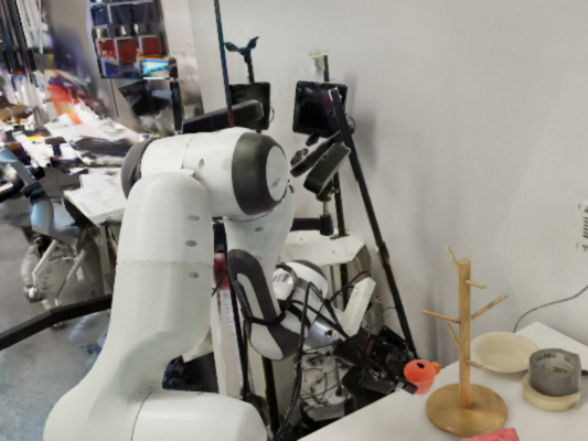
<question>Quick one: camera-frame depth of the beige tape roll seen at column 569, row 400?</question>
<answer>137cm</answer>
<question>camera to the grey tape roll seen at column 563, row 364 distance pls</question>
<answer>144cm</answer>
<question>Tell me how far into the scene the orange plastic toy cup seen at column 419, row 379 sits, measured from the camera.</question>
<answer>130cm</answer>
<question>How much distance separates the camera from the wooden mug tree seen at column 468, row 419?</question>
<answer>136cm</answer>
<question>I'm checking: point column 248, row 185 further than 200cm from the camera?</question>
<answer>no</answer>
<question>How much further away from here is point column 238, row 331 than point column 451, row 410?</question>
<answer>52cm</answer>
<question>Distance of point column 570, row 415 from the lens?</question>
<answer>136cm</answer>
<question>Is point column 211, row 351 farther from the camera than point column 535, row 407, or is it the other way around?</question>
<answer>point column 211, row 351</answer>
